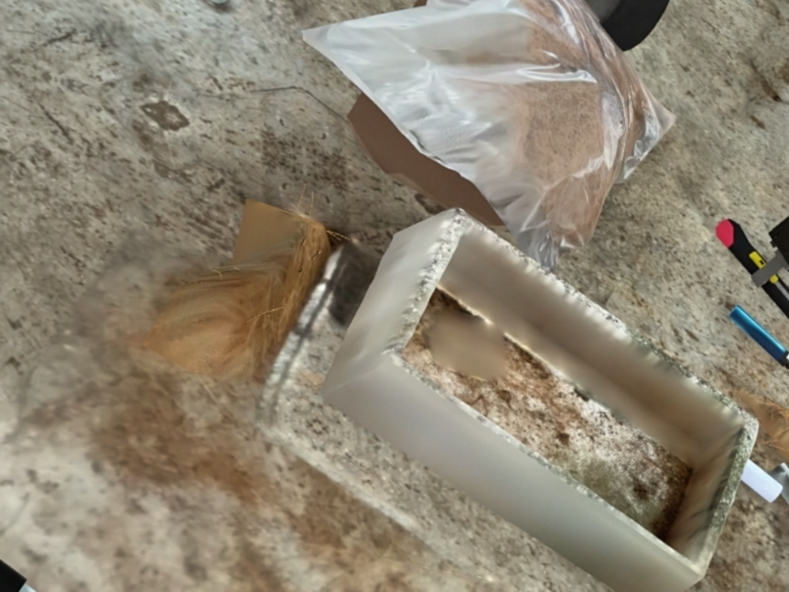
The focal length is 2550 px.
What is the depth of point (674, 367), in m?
2.268
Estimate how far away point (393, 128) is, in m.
2.341
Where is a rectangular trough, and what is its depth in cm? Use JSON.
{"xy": [633, 478], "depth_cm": 223.1}
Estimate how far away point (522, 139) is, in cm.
227.2
